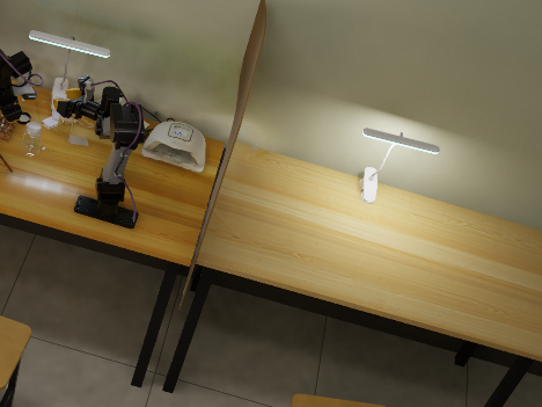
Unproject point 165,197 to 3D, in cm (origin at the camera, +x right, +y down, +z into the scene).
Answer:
(-34.9, -1.9, 379.5)

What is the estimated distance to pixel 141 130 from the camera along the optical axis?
3384mm

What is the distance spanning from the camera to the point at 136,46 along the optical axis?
3861 mm

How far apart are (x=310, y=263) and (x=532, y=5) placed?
107.0 cm

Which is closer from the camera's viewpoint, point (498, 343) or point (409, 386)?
point (498, 343)

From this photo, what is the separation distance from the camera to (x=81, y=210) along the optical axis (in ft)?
11.931

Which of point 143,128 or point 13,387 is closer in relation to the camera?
point 143,128

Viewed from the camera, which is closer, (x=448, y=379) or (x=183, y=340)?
(x=183, y=340)

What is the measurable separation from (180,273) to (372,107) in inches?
44.87

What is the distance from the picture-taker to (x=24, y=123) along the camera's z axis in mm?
3854

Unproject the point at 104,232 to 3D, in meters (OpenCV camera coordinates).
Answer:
(-0.522, 0.091, 3.619)

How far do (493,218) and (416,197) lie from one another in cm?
29.4

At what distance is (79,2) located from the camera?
148.36 inches

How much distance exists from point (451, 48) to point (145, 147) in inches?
42.24

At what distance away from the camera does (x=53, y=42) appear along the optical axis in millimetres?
3670

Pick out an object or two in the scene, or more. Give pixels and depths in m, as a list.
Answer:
- white desk lamp [58,89]: 3.947 m
- white uv nail lamp [165,137]: 3.858 m

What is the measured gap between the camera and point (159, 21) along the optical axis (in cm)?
377.8

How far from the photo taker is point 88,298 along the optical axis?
437.6 cm
